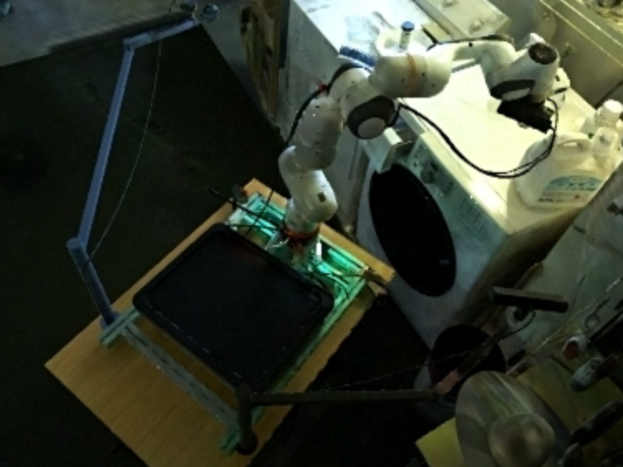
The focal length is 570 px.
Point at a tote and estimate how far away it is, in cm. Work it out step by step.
Location: (196, 295)
Edge pixels: (191, 357), (274, 255)
Span in the image = sqrt((274 - 191)^2 + (357 - 255)^2) = 132 px
Actual span ≈ 37.6 cm
Distance from the camera = focal length * actual span / span in the image = 570 * 37.6 / 132 = 162.4 cm
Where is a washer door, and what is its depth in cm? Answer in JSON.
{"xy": [408, 249], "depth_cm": 222.4}
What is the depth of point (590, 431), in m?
1.275
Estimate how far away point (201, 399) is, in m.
1.548
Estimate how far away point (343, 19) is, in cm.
252.1
